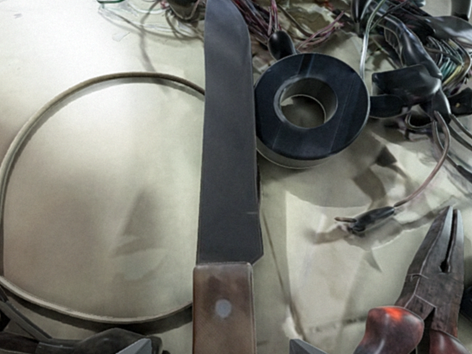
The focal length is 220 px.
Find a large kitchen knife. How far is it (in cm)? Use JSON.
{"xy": [231, 316], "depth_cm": 9.3}
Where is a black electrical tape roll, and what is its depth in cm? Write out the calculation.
Location: (330, 75)
Endpoints: (310, 52), (314, 166)
Size in the image = sqrt((314 - 310)**2 + (166 - 52)**2) = 114 px
Real size ~ 7.4 cm
Distance = focal length * real size / size in the image = 220 * 7.4 / 114 = 14.3 cm
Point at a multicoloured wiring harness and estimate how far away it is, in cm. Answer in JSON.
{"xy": [391, 88], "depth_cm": 14.6}
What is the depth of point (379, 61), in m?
0.18
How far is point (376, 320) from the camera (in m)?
0.10
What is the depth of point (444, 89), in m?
0.14
